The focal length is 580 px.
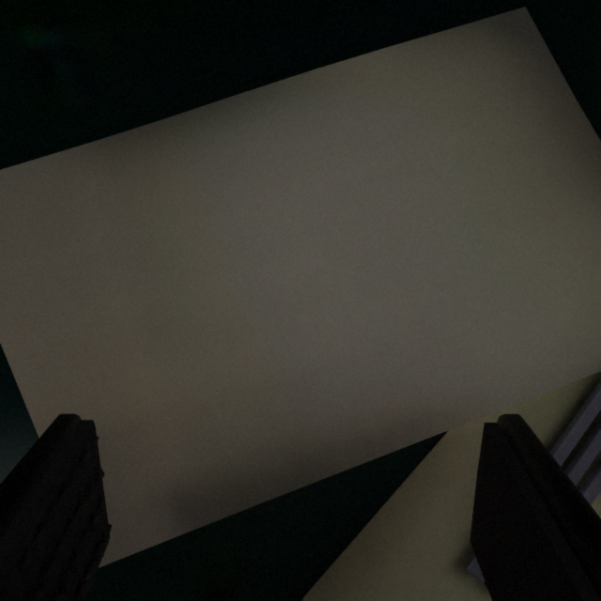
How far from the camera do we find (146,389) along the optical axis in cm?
16.4

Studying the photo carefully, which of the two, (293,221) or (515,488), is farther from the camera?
(293,221)

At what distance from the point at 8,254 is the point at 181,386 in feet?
0.209

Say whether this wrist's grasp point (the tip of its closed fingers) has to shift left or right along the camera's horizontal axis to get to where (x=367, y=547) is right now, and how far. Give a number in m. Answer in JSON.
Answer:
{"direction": "right", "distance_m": 0.020}

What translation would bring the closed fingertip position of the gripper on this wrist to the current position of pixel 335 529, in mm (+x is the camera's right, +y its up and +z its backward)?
(12, -32, -61)

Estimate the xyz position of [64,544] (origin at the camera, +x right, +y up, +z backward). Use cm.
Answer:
(-3.3, -3.4, -8.1)

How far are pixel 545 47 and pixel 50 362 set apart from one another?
0.592 ft

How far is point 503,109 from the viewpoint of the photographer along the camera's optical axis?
0.601 feet

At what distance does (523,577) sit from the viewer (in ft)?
0.256

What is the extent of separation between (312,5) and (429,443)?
5.62 inches

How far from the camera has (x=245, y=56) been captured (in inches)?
7.30

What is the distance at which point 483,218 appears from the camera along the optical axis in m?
0.176

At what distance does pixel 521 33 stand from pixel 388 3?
0.044m

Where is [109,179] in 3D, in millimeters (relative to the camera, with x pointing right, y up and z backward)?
(-57, 36, -175)

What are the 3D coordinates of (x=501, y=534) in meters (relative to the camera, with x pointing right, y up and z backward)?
(0.030, -0.035, -0.086)

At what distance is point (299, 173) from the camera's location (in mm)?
177

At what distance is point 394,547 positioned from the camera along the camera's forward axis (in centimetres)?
15.8

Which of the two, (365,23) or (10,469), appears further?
(365,23)

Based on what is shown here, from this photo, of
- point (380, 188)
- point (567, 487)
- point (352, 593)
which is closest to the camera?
point (567, 487)

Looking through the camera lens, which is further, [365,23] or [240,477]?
[365,23]

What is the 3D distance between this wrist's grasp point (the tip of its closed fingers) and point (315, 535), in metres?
0.070

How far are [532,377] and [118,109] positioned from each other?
148 mm

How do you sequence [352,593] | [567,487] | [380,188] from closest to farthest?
[567,487], [352,593], [380,188]

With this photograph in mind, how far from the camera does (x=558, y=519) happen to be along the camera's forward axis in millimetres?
73

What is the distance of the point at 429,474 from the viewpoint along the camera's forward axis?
0.162m

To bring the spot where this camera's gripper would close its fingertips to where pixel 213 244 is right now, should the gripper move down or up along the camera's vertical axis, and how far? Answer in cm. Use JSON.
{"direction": "up", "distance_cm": 4.7}
